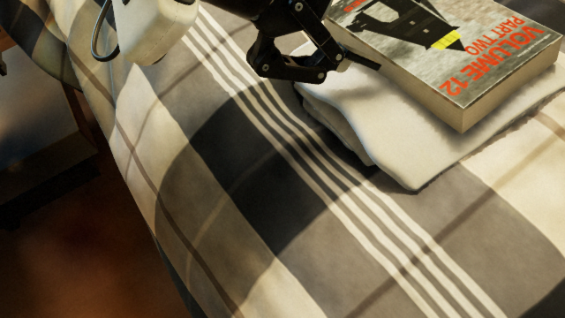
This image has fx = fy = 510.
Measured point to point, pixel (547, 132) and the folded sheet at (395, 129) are 11.5cm apart.
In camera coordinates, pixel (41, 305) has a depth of 113.8cm.
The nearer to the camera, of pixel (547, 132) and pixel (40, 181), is pixel (547, 132).
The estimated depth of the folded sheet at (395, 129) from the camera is 40.8cm.
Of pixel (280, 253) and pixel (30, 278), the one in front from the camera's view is pixel (280, 253).
